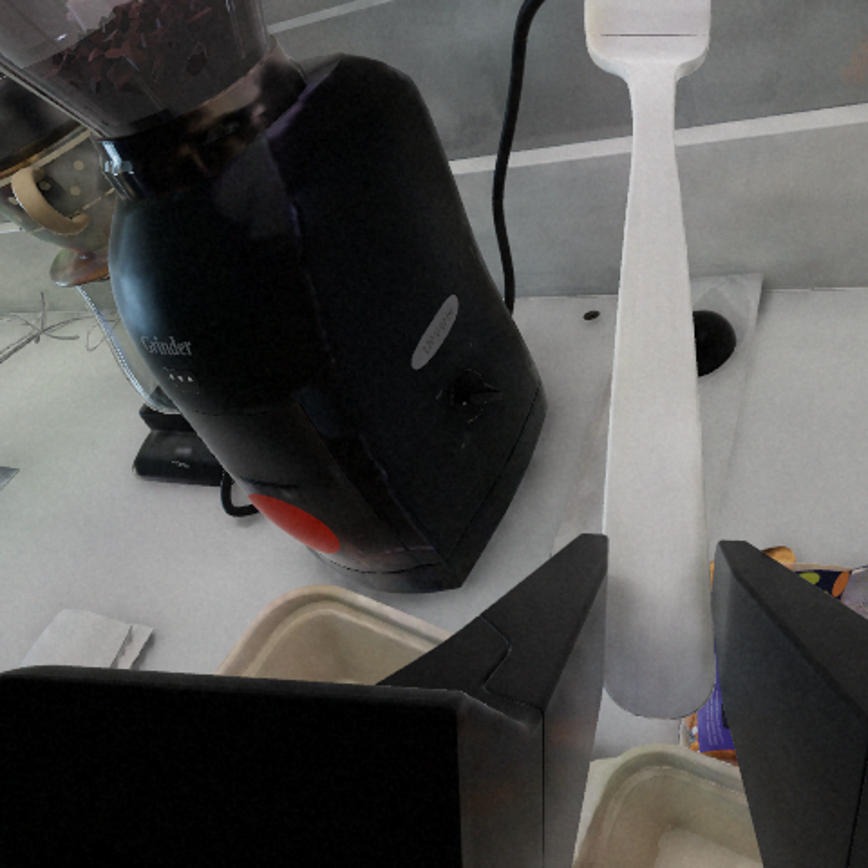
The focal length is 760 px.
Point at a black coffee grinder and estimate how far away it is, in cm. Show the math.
Position in the image: (402, 364)
Opposite edges: (222, 90), (433, 592)
Size in pixels = √((433 - 222)² + (592 - 90)²) = 545 px
Physical size ≈ 24.4 cm
Distance from the camera = focal length · physical size / size in pixels = 760 · 24.4 / 545 = 34.0 cm
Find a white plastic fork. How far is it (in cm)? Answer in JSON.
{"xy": [642, 458], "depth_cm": 11.9}
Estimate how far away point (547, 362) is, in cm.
49.5
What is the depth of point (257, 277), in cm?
27.1
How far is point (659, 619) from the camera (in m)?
0.11
